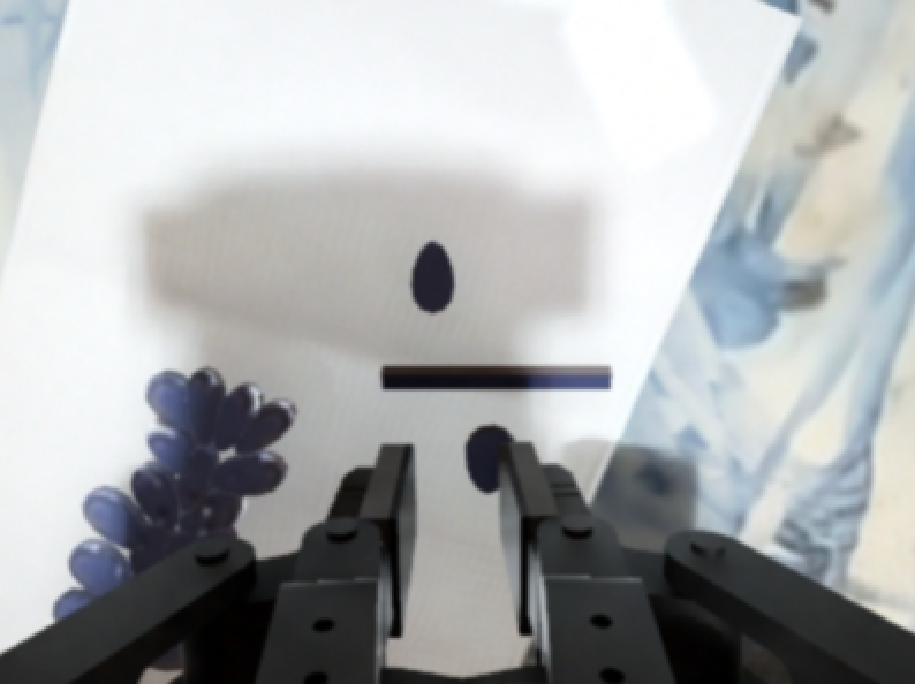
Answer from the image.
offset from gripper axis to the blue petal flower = left: 6.2 cm; up: 0.3 cm
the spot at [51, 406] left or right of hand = left
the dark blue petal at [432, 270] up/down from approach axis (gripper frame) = up: 4.5 cm
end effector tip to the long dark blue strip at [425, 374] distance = 2.9 cm
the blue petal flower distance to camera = 16.6 cm
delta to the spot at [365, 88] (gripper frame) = left: 2.0 cm; up: 8.4 cm; forward: 2.3 cm
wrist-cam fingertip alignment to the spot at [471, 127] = right: 0.3 cm; up: 7.6 cm
